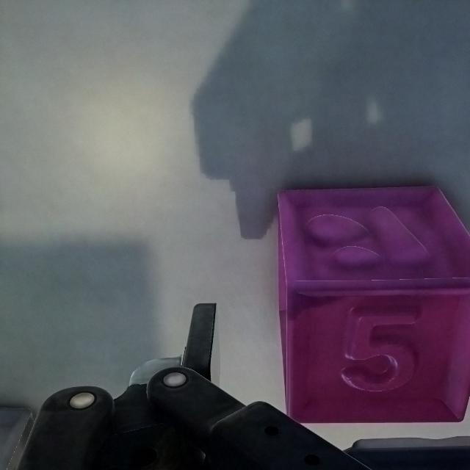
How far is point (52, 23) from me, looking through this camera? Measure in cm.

about 15.3 centimeters

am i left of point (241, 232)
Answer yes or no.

no

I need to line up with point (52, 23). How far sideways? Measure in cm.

left 9.1 centimeters

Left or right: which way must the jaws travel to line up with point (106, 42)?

left

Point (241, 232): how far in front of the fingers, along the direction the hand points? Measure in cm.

about 2.6 centimeters

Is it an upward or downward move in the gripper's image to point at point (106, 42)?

up

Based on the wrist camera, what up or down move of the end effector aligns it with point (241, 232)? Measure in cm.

up 1.7 centimeters

